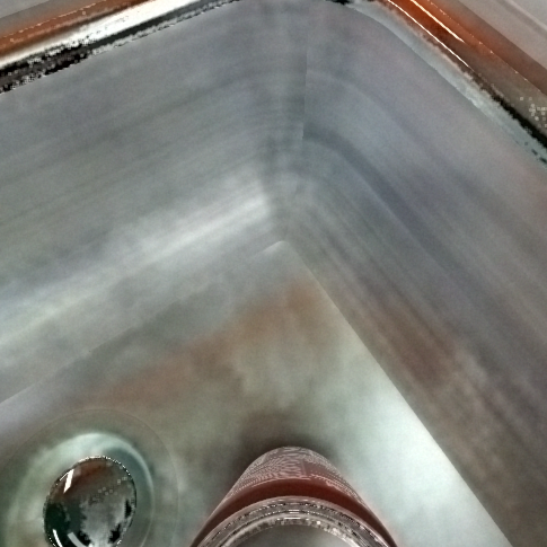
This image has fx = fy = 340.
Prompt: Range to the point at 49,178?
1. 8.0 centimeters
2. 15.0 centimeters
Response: 2.

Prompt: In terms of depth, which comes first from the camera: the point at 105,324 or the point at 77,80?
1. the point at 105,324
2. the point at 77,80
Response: 2.

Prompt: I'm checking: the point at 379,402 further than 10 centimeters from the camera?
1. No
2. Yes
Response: 2.

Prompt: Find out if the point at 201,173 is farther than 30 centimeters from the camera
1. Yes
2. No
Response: 2.

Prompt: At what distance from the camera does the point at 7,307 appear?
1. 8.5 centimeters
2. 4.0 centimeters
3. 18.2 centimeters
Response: 3.

